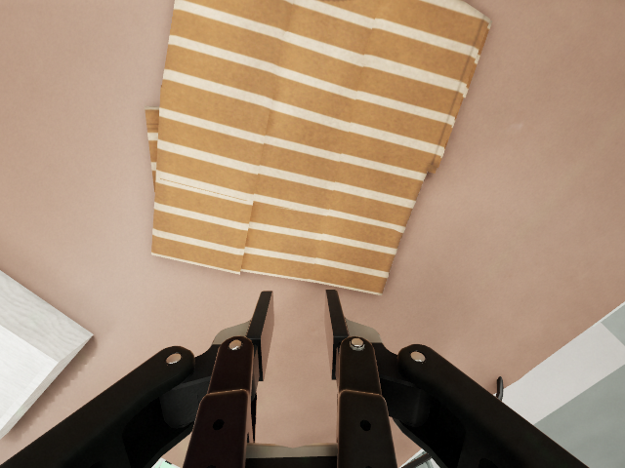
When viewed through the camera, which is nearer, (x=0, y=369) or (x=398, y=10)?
(x=398, y=10)

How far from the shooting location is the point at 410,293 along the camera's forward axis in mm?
275

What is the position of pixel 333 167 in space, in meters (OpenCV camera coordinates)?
(0.019, -0.061, 0.225)

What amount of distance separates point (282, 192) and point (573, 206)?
28.6 centimetres

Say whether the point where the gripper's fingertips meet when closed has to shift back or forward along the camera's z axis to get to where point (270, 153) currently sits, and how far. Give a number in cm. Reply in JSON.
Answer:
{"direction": "forward", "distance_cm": 8.4}

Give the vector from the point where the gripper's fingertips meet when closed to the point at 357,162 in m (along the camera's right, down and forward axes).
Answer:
(0.048, -0.104, 0.092)

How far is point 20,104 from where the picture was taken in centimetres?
21.5

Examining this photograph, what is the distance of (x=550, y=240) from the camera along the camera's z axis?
0.26 meters

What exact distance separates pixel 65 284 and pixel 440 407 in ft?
1.20

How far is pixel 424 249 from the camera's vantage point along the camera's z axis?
0.26 m

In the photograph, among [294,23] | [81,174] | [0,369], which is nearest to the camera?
[294,23]

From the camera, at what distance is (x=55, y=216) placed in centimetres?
24.4

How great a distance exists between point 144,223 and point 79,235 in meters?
0.07

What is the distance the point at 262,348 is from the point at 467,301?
267mm

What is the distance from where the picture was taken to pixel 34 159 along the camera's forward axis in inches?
8.99

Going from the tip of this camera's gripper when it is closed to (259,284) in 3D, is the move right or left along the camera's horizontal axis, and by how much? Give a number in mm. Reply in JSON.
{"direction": "left", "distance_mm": 52}

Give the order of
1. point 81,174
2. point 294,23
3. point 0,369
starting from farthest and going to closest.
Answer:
point 0,369 → point 81,174 → point 294,23

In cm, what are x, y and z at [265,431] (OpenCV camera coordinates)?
(-6.5, 26.7, 32.9)

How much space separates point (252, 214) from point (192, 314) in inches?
5.70

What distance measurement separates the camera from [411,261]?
265mm

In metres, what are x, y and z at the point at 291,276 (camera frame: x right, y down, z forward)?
(-0.023, 0.044, 0.257)

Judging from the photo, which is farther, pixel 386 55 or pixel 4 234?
pixel 4 234

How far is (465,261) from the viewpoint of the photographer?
266mm

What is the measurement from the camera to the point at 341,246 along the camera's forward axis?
0.815 ft

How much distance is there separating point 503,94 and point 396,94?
0.318 ft

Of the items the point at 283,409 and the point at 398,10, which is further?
the point at 283,409

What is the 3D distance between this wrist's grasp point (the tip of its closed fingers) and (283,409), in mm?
270
